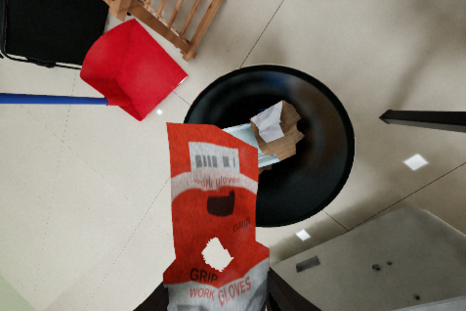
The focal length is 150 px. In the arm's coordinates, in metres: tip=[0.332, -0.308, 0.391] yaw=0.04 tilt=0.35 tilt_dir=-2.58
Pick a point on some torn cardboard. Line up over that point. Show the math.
Torn cardboard: at (274, 122)
Going straight down, the gripper lands at: (254, 150)
Gap right in the image: about 0.039 m
Gap up in the image: about 0.078 m
Image right, in the arm's axes = (cos(yaw), sin(yaw)) = (cos(0.04), sin(0.04)) = (0.999, 0.040)
Image up, in the arm's axes = (-sin(yaw), cos(yaw)) = (-0.040, 0.999)
Move = gap right * image right + gap up * image up = 0.039 * (0.999, 0.040) + 0.078 * (-0.040, 0.999) = (0.036, 0.079) m
New position = tip + move = (0.332, -0.308) + (0.036, 0.079) = (0.368, -0.229) m
Distance to move = sqrt(0.036^2 + 0.079^2) = 0.087 m
Lined up before the move (within 0.02 m)? 0.087 >= 0.02, so no
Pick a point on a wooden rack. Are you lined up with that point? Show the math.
Wooden rack: at (122, 9)
Going straight down, the gripper lands at: (254, 150)
Gap right in the image: about -0.216 m
Gap up in the image: about 0.262 m
Image right, in the arm's axes = (cos(yaw), sin(yaw)) = (cos(0.04), sin(0.04)) = (0.999, 0.040)
Image up, in the arm's axes = (-sin(yaw), cos(yaw)) = (-0.040, 0.999)
Move = gap right * image right + gap up * image up = -0.216 * (0.999, 0.040) + 0.262 * (-0.040, 0.999) = (-0.226, 0.253) m
New position = tip + move = (0.332, -0.308) + (-0.226, 0.253) = (0.106, -0.055) m
Distance to move = sqrt((-0.226)^2 + 0.253^2) = 0.339 m
Lined up (within 0.02 m)? 0.339 >= 0.02, so no
